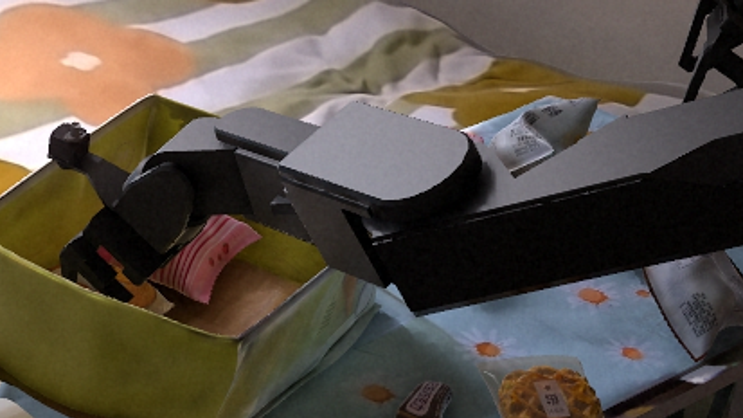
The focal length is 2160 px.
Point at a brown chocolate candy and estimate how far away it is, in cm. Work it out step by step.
Position in the image: (423, 408)
Endpoints: (404, 399), (442, 415)
Apparent size = √((442 − 404)² + (415 − 399)²) = 41 px
Actual size ≈ 3.4 cm
Depth = focal length × actual size ÷ apparent size = 2160 × 3.4 ÷ 41 = 179.1 cm
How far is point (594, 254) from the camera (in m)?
1.39
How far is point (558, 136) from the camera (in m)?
2.12
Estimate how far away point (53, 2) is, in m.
2.79
